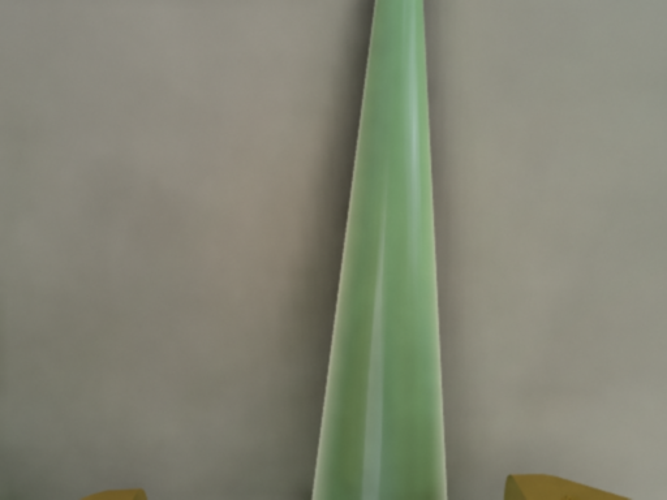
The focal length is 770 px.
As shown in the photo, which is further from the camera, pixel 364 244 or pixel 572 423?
pixel 572 423

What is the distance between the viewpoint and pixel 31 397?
0.325 ft

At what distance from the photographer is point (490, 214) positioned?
8.3 cm

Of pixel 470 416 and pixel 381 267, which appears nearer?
pixel 381 267

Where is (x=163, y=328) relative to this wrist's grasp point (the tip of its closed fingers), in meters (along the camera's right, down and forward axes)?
(-0.020, -0.021, 0.000)

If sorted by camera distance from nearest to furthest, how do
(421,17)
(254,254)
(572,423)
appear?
(421,17), (254,254), (572,423)

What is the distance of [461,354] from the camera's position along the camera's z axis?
3.81 inches

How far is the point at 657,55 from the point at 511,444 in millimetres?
59

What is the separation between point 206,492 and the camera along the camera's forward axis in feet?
0.372

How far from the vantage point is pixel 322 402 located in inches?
4.00

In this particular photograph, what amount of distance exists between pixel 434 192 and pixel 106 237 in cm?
3.6

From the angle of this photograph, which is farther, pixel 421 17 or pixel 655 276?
pixel 655 276

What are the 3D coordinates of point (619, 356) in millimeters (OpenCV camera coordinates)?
(36, 14, 98)

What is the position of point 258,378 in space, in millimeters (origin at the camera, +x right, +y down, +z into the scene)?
(-10, 16, 98)

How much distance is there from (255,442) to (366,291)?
0.040m

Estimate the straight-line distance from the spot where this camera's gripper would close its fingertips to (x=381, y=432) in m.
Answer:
0.016

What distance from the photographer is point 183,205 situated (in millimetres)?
81

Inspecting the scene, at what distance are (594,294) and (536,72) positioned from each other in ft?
0.102

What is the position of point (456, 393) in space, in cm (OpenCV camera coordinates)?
(1.6, 1.9, 10.1)

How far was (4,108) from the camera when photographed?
74 millimetres

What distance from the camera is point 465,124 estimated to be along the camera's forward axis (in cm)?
7.6

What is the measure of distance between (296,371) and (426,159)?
0.038 metres

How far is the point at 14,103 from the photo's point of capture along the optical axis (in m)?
0.073

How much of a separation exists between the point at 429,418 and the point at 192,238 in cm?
3.2

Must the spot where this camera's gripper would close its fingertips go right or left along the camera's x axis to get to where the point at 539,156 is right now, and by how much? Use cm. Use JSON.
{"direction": "right", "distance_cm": 2.2}

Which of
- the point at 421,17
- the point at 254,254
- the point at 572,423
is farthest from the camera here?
the point at 572,423

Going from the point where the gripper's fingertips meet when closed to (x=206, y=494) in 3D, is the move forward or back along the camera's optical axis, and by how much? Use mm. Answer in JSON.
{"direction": "forward", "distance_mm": 21}
